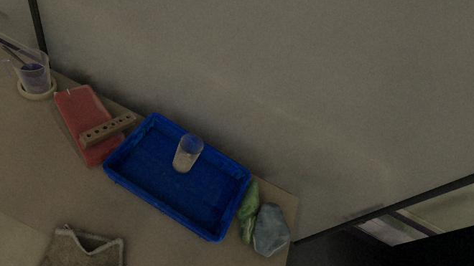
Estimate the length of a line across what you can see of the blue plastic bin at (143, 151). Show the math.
Physical size ≈ 36.3 cm
Opposite edges: (124, 139), (235, 210)
Size in the image = √((235 − 124)² + (210 − 139)²) = 132 px
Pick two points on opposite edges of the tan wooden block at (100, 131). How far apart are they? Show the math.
Physical size ≈ 15.5 cm
Opposite edges: (81, 141), (134, 116)
Size in the image = √((134 − 81)² + (141 − 116)²) = 59 px
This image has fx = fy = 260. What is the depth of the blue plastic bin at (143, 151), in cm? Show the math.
Distance from the camera = focal length × physical size ÷ size in the image = 260 × 36.3 ÷ 132 = 71.5 cm
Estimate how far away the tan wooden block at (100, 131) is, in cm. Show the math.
Distance from the camera = focal length × physical size ÷ size in the image = 260 × 15.5 ÷ 59 = 68.3 cm
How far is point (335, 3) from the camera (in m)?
0.541
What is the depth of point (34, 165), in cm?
66.7
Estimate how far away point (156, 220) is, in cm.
68.7
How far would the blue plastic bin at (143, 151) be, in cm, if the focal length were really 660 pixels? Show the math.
Distance from the camera = focal length × physical size ÷ size in the image = 660 × 36.3 ÷ 132 = 181.5 cm
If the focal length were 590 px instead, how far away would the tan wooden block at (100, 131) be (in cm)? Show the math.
Distance from the camera = focal length × physical size ÷ size in the image = 590 × 15.5 ÷ 59 = 155.0 cm
